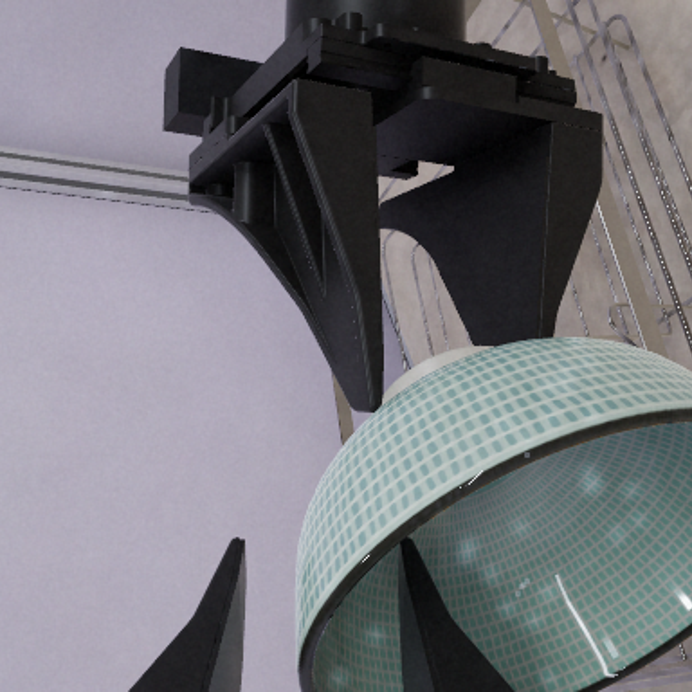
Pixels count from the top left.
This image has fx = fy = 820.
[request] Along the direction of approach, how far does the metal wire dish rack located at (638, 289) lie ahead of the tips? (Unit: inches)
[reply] ~7.5 inches
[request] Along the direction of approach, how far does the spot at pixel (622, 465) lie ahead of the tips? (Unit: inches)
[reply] ~1.0 inches
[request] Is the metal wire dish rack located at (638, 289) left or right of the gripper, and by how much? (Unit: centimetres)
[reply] 14.0 centimetres right
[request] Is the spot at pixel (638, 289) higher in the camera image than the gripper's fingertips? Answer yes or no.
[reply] Yes
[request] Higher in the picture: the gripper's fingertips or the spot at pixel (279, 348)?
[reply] The spot at pixel (279, 348)
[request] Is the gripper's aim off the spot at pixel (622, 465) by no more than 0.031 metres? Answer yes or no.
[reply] No
